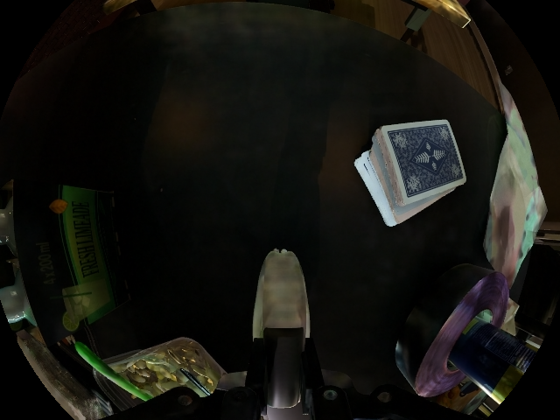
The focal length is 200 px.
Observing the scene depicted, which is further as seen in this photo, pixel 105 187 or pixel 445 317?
pixel 105 187

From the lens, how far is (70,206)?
0.095 m

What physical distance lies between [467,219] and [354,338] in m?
0.176

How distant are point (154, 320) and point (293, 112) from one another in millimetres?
235

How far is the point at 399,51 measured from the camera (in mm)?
157

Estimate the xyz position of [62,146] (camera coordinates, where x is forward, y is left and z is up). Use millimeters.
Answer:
(154, 304, 89)

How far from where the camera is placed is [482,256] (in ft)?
0.509

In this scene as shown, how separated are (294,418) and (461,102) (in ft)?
1.461

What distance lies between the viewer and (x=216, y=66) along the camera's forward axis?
0.155 metres

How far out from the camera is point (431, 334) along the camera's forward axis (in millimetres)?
113

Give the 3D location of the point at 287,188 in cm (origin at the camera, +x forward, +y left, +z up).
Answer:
(15.5, -0.6, 1.6)

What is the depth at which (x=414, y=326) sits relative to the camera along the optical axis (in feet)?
0.454

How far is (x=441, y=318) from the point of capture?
0.374 ft

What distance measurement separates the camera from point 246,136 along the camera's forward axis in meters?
0.155

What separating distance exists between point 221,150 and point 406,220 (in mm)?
169

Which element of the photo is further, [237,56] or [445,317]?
[237,56]

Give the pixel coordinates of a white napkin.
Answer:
(502,239)
